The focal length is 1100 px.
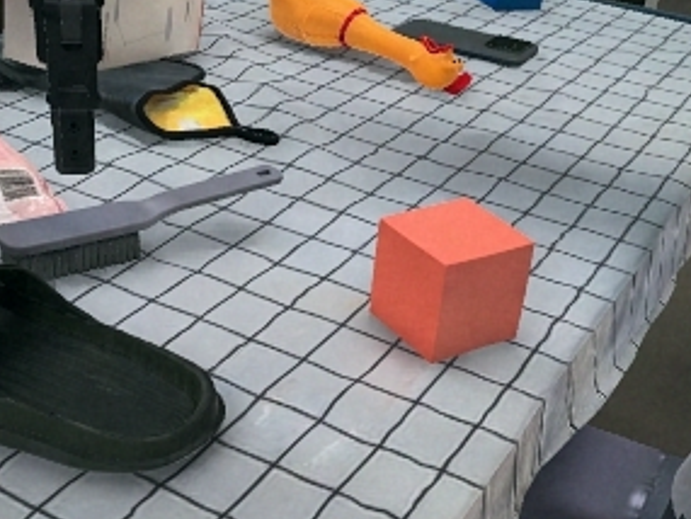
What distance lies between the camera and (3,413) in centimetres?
55.3

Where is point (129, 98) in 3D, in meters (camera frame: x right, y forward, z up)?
(-0.182, 0.932, 0.135)

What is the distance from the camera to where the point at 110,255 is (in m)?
0.73

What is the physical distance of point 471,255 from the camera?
0.65m

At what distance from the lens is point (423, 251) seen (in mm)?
648

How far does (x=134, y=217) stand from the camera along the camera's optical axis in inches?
29.00

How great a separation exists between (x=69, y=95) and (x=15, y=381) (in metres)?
0.16

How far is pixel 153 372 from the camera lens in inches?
23.88

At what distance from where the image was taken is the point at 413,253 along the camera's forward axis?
2.158 feet

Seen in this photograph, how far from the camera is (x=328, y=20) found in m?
1.14

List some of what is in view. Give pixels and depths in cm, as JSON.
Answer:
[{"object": "orange rubber chicken", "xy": [299, 8], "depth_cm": 115.9}, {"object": "coral red cube", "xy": [476, 260], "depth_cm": 64.5}, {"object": "grey brush", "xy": [115, 236], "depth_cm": 72.5}]

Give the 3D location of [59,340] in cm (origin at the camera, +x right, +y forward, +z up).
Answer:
(-16.5, 62.8, -4.7)
